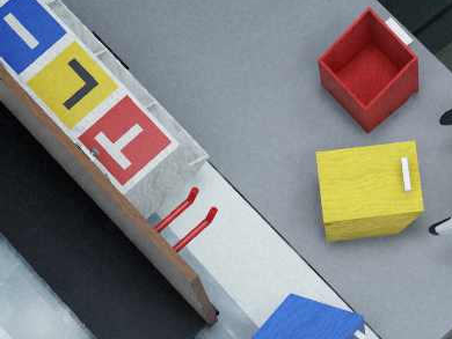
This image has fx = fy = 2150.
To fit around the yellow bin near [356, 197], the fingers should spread 0.1 m.
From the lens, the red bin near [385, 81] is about 2.2 m away.
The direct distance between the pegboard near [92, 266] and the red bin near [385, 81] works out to 0.4 m.
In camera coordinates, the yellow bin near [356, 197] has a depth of 2.1 m.
